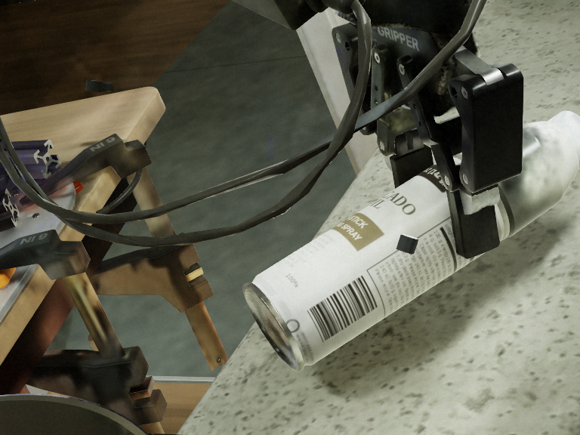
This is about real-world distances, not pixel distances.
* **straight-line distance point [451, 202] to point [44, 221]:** 21.0 in
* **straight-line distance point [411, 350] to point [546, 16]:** 13.8 in
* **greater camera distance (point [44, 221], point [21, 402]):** Point [44, 221]
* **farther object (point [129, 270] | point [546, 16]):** Point [129, 270]
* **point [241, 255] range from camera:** 106.1 in
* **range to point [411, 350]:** 30.8 in
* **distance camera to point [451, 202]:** 29.3 in
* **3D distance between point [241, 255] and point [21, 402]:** 81.6 in
